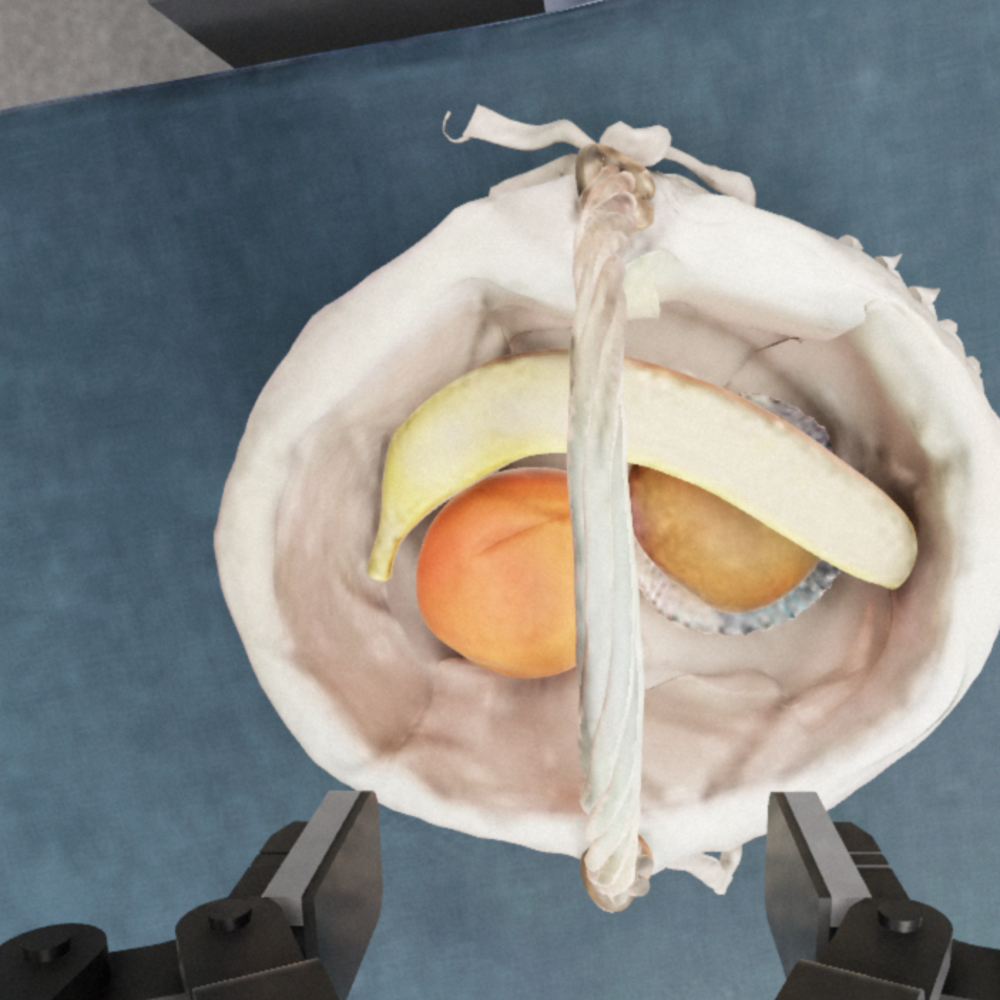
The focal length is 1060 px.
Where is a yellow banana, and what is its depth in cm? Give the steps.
Position in the image: (829, 495)
Edges: (743, 511), (788, 423)
Size in the image = sqrt((788 - 743)**2 + (511 - 423)**2) = 99 px
True size ~ 3.0 cm
Distance = focal length * true size / size in the image = 1060 * 3.0 / 99 = 32.1 cm
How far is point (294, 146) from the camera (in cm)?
39.1
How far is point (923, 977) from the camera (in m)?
0.113
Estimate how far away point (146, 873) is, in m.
0.472
